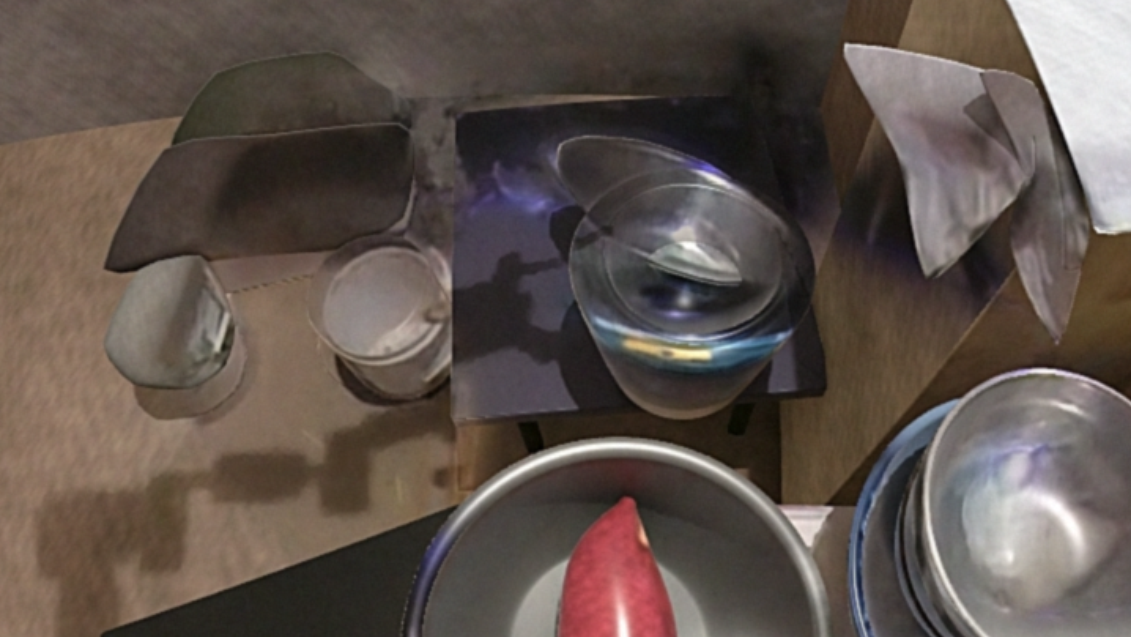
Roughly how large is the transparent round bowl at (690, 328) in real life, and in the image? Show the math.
Actual span ≈ 33.0 cm
Opposite edges: (678, 151), (710, 414)
Span in the image = √((710 - 678)² + (414 - 151)²) = 265 px
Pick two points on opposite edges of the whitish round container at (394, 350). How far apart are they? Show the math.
Actual span ≈ 29.7 cm
Opposite edges: (334, 251), (445, 378)
Span in the image = √((445 - 334)² + (378 - 251)²) = 169 px
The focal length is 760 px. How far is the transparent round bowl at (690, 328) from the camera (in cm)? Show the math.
Distance from the camera = focal length · actual span / span in the image = 760 · 33.0 / 265 = 94.6 cm
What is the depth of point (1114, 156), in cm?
33.4
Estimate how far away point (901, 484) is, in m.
0.36
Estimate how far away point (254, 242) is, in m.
1.29
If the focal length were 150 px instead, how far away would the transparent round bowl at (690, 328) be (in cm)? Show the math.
Distance from the camera = focal length · actual span / span in the image = 150 · 33.0 / 265 = 18.7 cm
